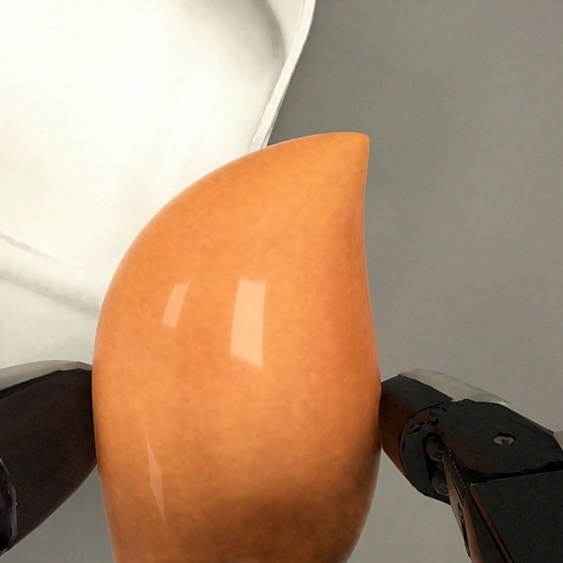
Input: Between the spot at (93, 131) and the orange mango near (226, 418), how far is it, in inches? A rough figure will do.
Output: Around 8 in.
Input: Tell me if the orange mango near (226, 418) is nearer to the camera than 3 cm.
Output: No.
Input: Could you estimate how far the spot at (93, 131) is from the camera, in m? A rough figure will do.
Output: 0.23 m, roughly.
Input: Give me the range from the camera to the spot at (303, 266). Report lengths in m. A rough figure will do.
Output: It's roughly 0.09 m from the lens.
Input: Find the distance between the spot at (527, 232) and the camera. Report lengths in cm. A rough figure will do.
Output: The camera is 25 cm from the spot at (527, 232).
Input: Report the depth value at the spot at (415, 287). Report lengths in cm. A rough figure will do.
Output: The depth is 26 cm.
